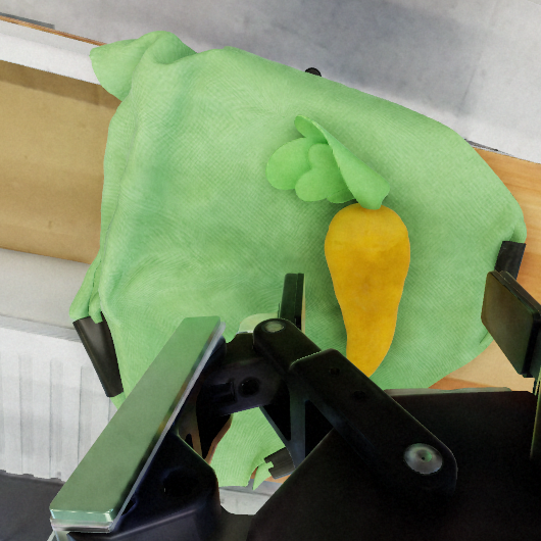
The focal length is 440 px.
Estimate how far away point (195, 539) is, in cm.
7.0
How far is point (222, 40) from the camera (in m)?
0.710
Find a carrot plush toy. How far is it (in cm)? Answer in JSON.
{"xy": [372, 234], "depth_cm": 19.8}
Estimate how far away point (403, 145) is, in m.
0.216
